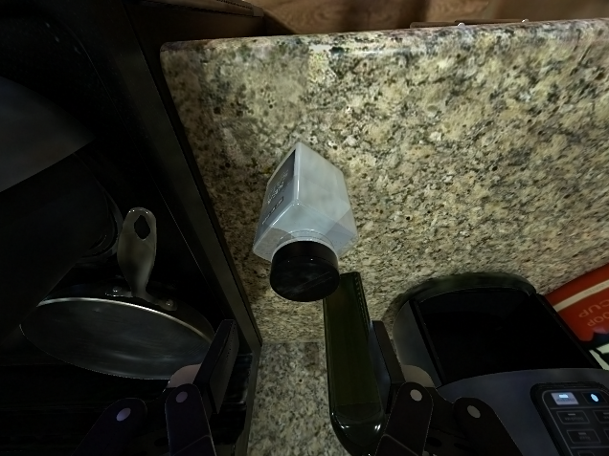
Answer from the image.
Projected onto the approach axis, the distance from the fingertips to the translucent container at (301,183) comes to 93 millimeters.
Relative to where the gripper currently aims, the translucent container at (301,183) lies 4 millimeters to the left and 66 millimeters up.
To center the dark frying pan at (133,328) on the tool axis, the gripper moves 309 millimeters to the left and 215 millimeters down.
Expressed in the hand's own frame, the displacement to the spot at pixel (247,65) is 57 millimeters to the left, 166 millimeters up and 161 millimeters forward.
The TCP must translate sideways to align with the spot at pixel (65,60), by 187 millimeters to the left.
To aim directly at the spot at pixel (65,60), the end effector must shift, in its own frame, up.
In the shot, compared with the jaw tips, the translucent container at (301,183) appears higher.
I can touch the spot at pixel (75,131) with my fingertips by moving 185 millimeters to the left, 107 millimeters up and 95 millimeters forward.
